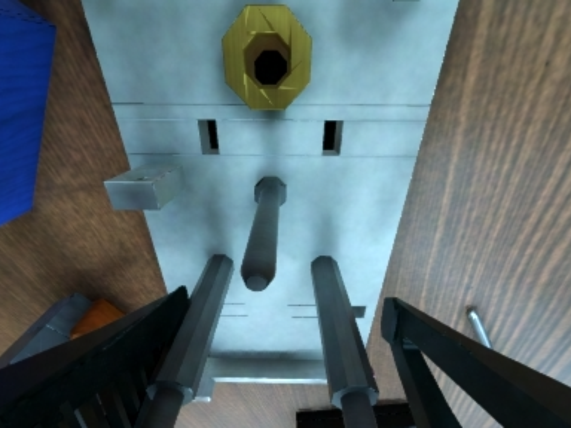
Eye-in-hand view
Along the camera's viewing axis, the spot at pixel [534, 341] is 19 cm out.
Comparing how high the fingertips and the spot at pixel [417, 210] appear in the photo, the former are lower.
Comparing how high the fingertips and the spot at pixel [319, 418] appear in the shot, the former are higher.
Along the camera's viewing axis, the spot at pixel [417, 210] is 12 cm out.
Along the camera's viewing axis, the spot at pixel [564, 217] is 12 cm out.
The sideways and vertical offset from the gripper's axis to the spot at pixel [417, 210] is 7 cm right and 3 cm up.
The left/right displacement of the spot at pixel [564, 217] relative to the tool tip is 15 cm right.
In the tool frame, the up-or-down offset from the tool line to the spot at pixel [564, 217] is 2 cm up.
